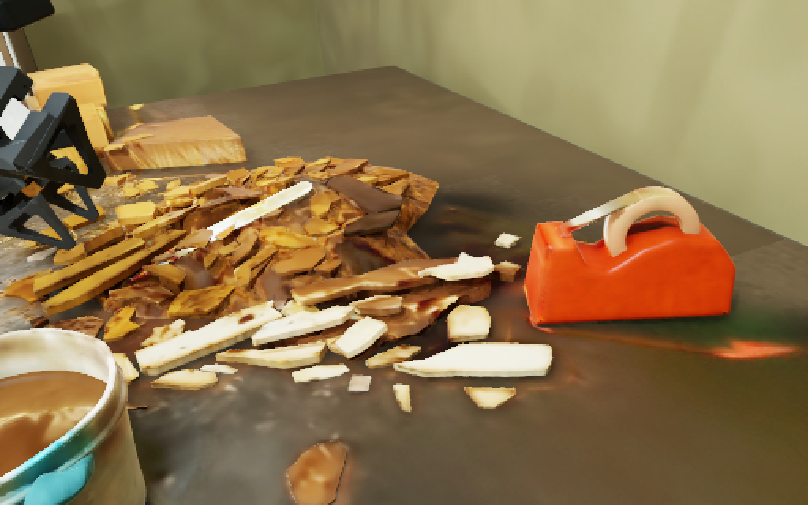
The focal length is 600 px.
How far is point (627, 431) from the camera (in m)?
0.47
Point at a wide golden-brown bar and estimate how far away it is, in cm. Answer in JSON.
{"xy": [74, 273], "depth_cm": 70.8}
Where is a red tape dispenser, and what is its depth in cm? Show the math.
Position in the image: (602, 281)
Opposite edges: (530, 258), (724, 249)
Size in pixels = √((724 - 530)² + (258 - 249)²) = 194 px
Actual size ≈ 17.5 cm
Depth = focal length × actual size / size in pixels = 600 × 17.5 / 194 = 54.1 cm
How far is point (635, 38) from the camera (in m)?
0.95
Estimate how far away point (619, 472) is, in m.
0.43
